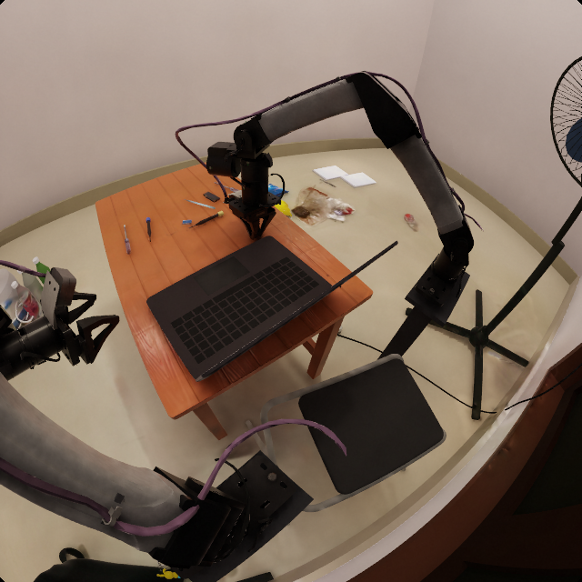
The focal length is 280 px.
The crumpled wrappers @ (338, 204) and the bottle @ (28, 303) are 167.7 cm apart.
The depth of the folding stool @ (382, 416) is 49.4 cm.
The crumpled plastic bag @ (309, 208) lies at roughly 148.8 cm from the camera.
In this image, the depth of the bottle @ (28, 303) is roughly 82.7 cm.
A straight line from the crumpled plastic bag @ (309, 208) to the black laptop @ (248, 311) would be 111.5 cm long.
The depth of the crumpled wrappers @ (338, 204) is 157.3 cm.
